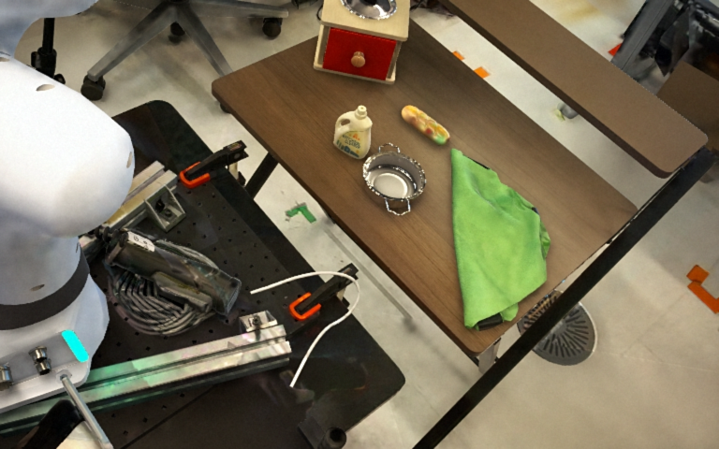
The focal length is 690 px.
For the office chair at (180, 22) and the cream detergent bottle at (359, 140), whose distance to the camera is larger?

Looks like the office chair.

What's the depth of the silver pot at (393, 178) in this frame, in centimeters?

Its depth is about 111.8 centimeters.

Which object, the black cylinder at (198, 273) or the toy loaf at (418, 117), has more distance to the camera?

My answer is the toy loaf.

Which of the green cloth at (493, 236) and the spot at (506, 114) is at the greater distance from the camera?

The spot at (506, 114) is more distant.

